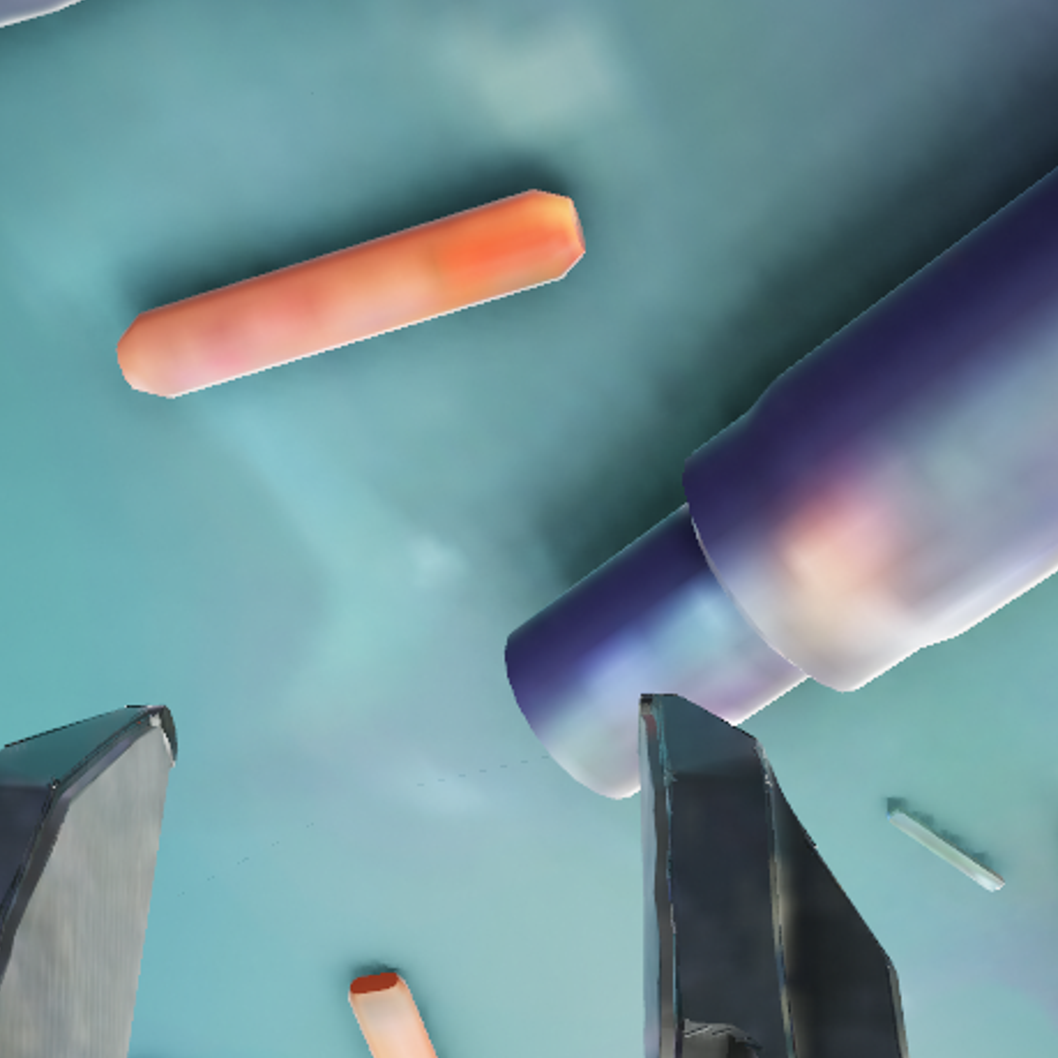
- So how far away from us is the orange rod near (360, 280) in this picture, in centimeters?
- approximately 19.5 centimeters
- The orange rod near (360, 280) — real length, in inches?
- approximately 1.9 inches
